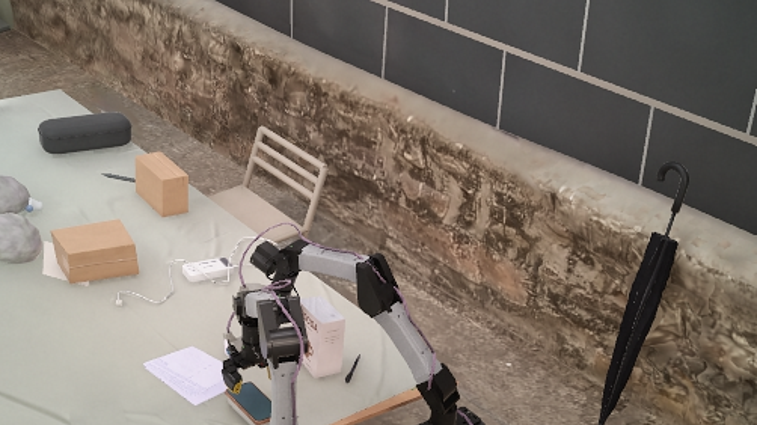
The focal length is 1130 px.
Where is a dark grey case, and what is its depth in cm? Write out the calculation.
Position in the image: (73, 130)
Edge pixels: (39, 138), (130, 127)
Span in the image = √((130 - 39)² + (138 - 127)²) = 92 px
Real span ≈ 34.2 cm
Depth = focal length · real span / span in the image = 1130 · 34.2 / 92 = 420.1 cm
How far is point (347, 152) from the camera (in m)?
4.39
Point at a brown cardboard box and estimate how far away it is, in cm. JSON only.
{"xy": [88, 246], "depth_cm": 331.8}
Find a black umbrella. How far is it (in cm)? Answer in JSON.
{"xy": [656, 273], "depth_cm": 320.1}
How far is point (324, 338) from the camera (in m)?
2.90
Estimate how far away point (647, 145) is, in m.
3.35
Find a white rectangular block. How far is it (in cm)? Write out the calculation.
Position in the image: (192, 273)
Edge pixels: (182, 274), (232, 265)
Span in the image = √((232 - 182)² + (274 - 265)²) = 51 px
Real span ≈ 15.3 cm
Depth = focal length · real span / span in the image = 1130 · 15.3 / 51 = 339.0 cm
